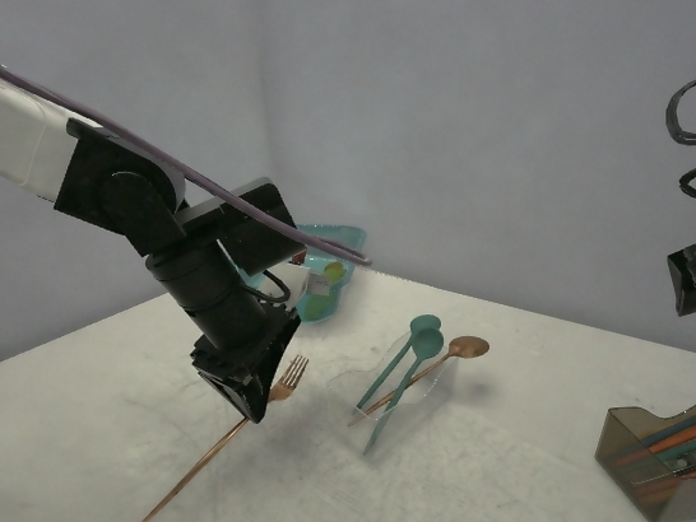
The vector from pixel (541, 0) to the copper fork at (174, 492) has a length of 0.769 m.
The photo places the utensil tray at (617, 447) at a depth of 0.340 m.
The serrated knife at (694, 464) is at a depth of 0.326 m.
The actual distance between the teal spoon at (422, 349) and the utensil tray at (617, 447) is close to 0.222 m.
